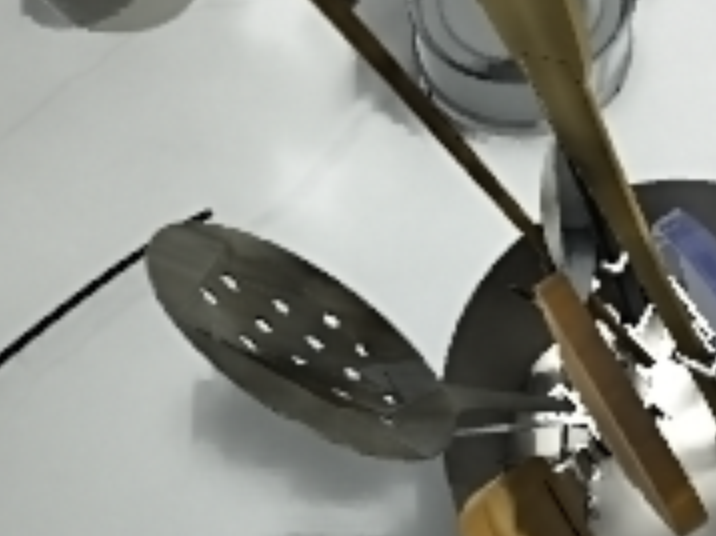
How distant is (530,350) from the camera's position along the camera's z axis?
1.088 feet

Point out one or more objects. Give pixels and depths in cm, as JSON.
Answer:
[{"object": "skimmer", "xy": [182, 282], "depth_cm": 14.1}]

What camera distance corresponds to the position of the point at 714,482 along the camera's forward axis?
28.7cm

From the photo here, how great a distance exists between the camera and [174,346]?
448 mm

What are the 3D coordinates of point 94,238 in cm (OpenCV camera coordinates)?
(-15.5, -1.2, 50.2)

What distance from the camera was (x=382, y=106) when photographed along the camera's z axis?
49.1cm

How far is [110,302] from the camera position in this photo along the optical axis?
18.72 inches

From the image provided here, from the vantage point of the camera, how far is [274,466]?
392mm

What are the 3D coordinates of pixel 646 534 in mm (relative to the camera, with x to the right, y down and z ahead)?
(155, 142, 287)

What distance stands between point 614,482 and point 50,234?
40.9cm

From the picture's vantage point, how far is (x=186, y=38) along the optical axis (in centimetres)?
56.6

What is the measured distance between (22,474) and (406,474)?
228 mm

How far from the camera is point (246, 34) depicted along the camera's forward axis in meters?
0.55
